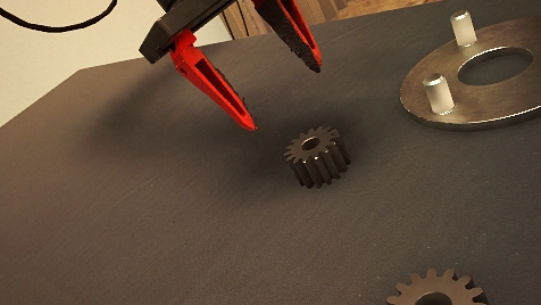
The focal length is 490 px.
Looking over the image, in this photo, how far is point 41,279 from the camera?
434 millimetres

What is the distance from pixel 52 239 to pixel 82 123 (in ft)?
1.115

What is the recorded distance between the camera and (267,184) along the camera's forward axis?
389mm

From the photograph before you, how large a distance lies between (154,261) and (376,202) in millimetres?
176

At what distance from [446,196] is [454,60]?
0.488ft

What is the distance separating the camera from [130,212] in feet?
1.508

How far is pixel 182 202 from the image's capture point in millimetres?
430

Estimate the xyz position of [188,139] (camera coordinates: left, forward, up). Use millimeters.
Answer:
(90, 536, 14)

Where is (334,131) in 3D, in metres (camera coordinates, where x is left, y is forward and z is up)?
(-0.046, 0.356, 0.015)

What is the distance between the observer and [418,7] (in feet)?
1.755

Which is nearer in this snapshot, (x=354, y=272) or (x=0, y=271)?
(x=354, y=272)

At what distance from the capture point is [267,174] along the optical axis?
0.401 meters

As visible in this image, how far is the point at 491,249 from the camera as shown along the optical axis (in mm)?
247

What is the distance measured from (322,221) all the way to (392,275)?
0.072 metres

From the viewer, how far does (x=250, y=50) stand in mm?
686

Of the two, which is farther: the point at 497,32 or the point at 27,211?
the point at 27,211

